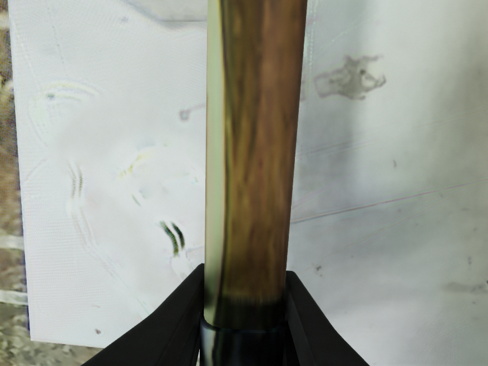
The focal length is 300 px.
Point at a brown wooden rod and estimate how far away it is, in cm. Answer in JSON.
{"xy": [256, 33], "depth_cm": 7.2}
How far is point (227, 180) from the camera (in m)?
0.078
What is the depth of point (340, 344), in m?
0.062
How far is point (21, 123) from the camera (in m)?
0.152
